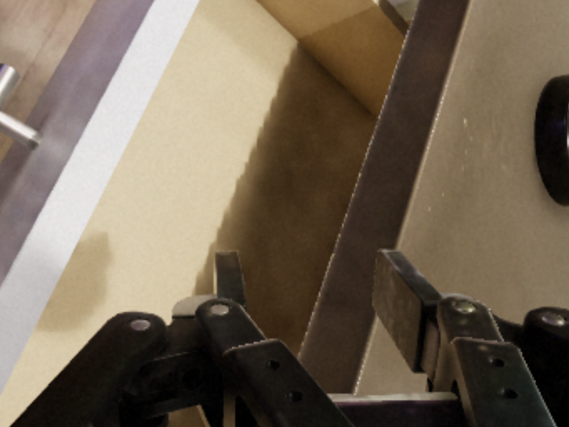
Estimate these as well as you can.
Along the viewing direction, how far away is the point at (357, 361) (centimetres)? -> 24.9 centimeters
What is the depth value of the point at (154, 352) (centimetres)? -> 10.8 centimeters
Order the point at (484, 374) and the point at (414, 261) by distance to the camera: which is closest? -> The point at (484, 374)
I want to know how far the point at (337, 319) is from the camera. Measure in centimetres. -> 26.9 centimeters
Tell me the distance from the viewpoint to the point at (357, 137). Measure in centimetres. -> 51.0 centimeters
distance camera the point at (448, 209)
Measure in centimetres. -> 29.6 centimeters
Estimate the distance that separates the point at (448, 209) and the point at (154, 352). Measure in centimetres. -> 22.5 centimeters
